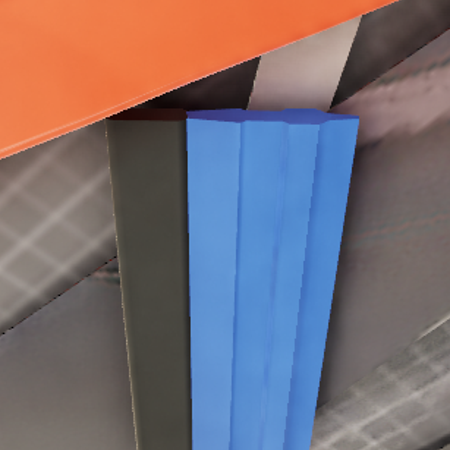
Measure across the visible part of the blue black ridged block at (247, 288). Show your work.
True span ~ 4.2 cm
Opposite edges: (121, 287), (333, 289)
Span in the image = sqrt((333 - 121)**2 + (289 - 287)**2) = 212 px
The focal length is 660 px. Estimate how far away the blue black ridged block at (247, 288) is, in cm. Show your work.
Distance from the camera = focal length * true span / span in the image = 660 * 4.2 / 212 = 13.1 cm
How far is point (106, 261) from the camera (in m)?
0.137
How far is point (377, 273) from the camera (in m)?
0.136
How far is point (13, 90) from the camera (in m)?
0.094
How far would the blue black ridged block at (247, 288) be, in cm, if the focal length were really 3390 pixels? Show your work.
Distance from the camera = focal length * true span / span in the image = 3390 * 4.2 / 212 = 67.2 cm
